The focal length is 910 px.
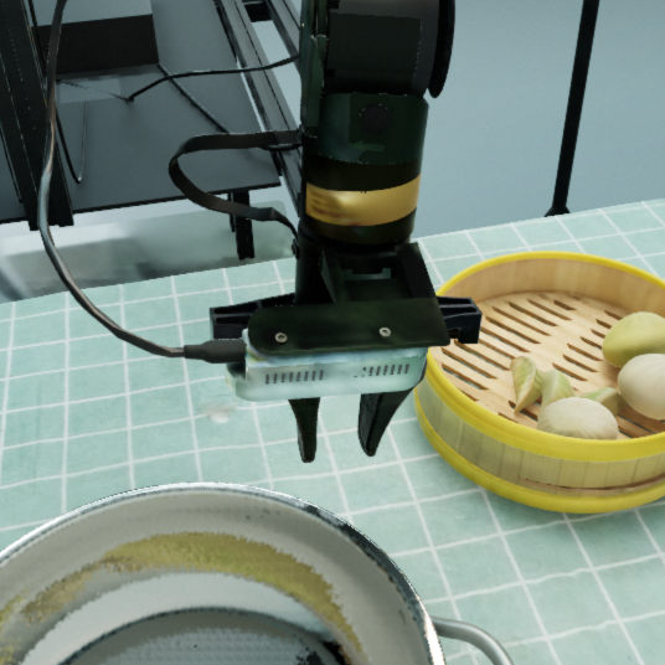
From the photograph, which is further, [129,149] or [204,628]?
[129,149]

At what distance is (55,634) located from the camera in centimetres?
53.2

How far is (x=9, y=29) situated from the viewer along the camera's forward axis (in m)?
0.815

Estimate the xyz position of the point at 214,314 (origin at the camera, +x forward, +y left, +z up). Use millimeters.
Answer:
(462, 60, 9)

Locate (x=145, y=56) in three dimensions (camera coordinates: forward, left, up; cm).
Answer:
(123.3, 25.4, 37.5)

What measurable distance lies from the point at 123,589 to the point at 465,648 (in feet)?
0.685

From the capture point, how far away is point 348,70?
38.8 centimetres

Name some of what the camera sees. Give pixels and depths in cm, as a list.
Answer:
- white round bun [654,383]: 61.5 cm
- green dumpling [531,376]: 64.6 cm

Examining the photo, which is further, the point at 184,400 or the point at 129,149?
the point at 129,149

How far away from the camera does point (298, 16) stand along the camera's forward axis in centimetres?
130.5

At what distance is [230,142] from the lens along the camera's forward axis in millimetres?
425

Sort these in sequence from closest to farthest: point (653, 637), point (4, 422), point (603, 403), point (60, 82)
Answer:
point (653, 637) → point (603, 403) → point (4, 422) → point (60, 82)

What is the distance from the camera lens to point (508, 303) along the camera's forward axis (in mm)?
750

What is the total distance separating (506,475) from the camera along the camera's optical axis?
61.0 cm

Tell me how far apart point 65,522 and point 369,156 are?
0.278 meters

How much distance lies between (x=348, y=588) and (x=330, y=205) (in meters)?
0.232

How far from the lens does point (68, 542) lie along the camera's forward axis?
1.731ft

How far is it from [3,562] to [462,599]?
0.272 metres
